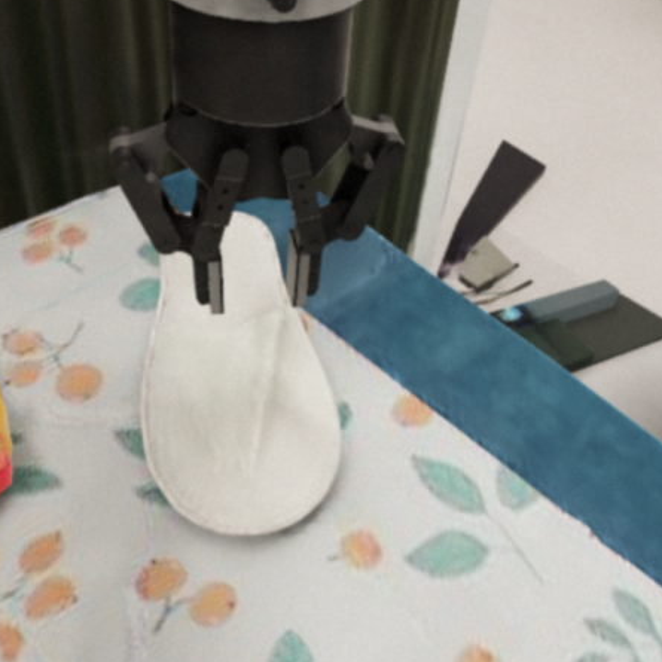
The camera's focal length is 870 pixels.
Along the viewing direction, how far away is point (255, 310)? approximately 56.3 cm
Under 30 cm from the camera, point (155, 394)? no
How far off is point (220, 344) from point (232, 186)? approximately 16.5 cm
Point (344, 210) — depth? approximately 42.7 cm
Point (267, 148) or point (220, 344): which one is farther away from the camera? point (220, 344)
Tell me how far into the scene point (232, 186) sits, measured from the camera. approximately 38.6 cm
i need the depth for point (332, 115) approximately 37.8 cm
